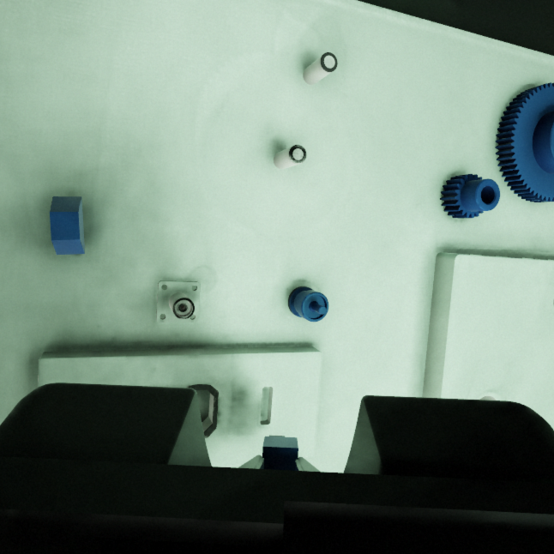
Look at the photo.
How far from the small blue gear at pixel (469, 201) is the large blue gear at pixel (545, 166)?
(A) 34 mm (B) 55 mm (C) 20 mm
(B) 55 mm
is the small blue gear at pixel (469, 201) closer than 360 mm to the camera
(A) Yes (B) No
(A) Yes
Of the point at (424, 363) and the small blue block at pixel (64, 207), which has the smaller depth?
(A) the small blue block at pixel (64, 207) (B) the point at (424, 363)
(A) the small blue block at pixel (64, 207)
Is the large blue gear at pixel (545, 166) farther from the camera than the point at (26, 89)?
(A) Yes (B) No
(A) Yes
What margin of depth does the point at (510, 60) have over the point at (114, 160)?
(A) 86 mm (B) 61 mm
(B) 61 mm
